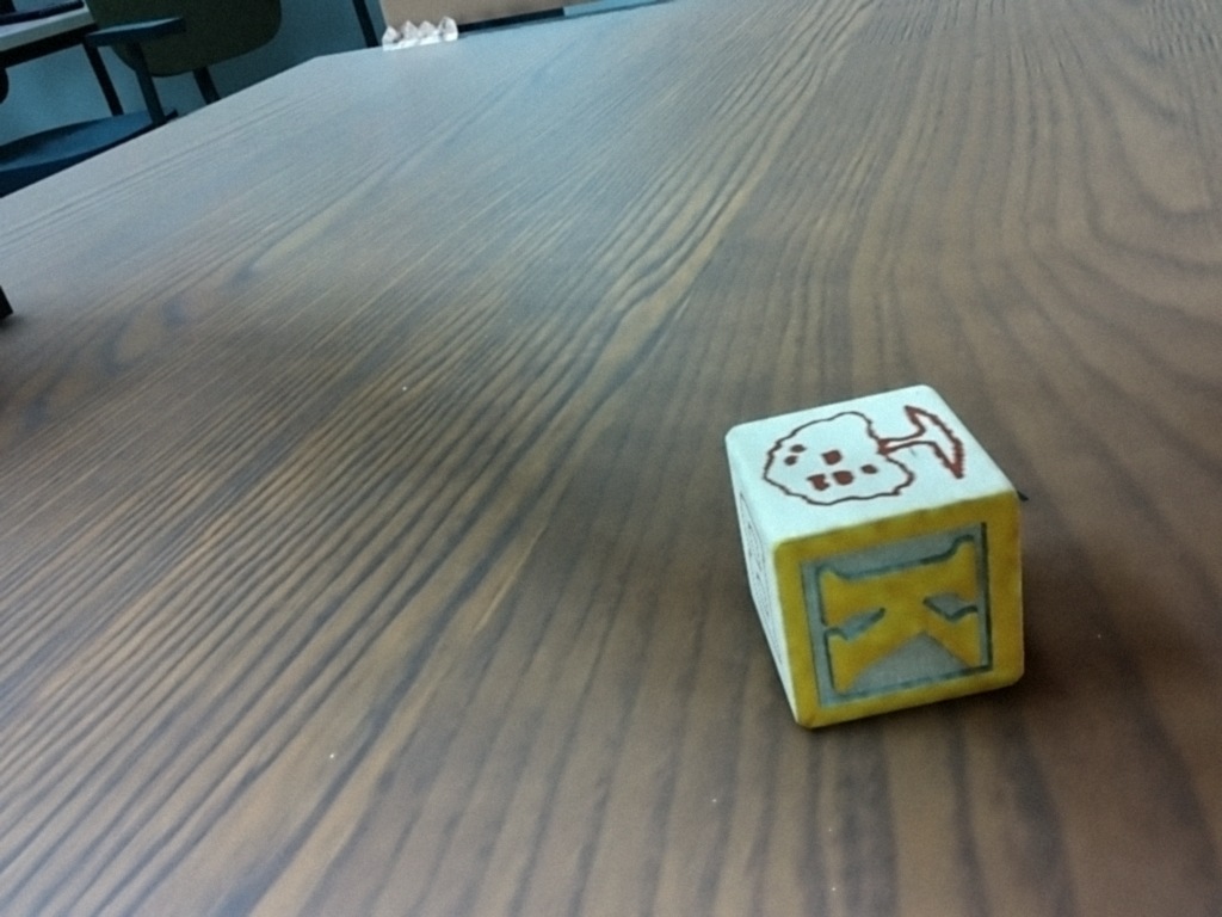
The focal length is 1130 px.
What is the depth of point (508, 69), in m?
0.64
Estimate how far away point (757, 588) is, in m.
0.16
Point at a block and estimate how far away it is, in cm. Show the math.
Pixel: (890, 588)
Endpoints: (853, 400), (919, 705)
Apparent span = √((919 - 853)² + (705 - 400)²) = 312 px
True span ≈ 4.1 cm
Distance = focal length × true span / apparent span = 1130 × 4.1 / 312 = 14.8 cm
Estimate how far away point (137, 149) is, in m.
0.66
